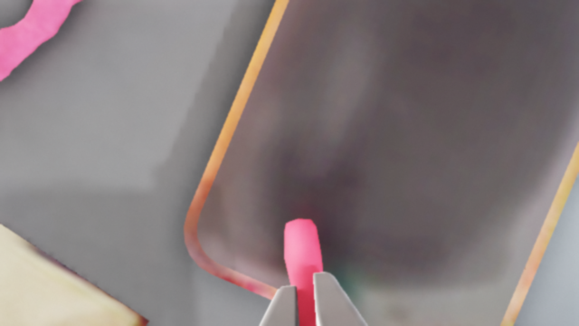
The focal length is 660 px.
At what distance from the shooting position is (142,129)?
6.90 inches

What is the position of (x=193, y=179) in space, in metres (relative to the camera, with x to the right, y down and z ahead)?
(-0.026, 0.004, 0.176)

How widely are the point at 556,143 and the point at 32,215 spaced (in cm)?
13.5

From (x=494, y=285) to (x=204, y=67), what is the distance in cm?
9.1

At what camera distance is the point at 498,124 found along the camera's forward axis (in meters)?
0.15

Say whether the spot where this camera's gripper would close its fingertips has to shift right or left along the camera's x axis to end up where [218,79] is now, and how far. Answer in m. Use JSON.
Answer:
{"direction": "left", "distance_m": 0.022}

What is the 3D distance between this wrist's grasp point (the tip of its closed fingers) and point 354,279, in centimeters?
3.6

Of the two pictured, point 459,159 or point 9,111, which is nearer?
point 459,159

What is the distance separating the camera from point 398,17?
0.15 m

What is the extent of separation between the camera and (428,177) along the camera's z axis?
0.499ft

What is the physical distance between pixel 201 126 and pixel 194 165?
11 millimetres

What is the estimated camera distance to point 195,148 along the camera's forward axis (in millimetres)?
176

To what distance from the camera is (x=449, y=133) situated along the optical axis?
152 millimetres

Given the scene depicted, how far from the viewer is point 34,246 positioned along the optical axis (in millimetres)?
177

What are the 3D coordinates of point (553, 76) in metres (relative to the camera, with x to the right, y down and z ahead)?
(0.061, -0.020, 0.151)

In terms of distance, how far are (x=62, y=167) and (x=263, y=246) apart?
2.44 inches

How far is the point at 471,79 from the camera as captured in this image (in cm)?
15.2

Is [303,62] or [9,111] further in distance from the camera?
[9,111]

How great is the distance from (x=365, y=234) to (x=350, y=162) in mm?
17

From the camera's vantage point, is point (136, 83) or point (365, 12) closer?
point (365, 12)

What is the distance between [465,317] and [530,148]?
42 millimetres

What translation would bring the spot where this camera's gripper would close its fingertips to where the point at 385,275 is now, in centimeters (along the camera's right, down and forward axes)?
(1.9, 0.0, 3.4)

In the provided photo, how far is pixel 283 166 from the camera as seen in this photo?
0.504ft

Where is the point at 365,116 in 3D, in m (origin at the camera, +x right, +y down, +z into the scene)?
(0.018, -0.011, 0.153)
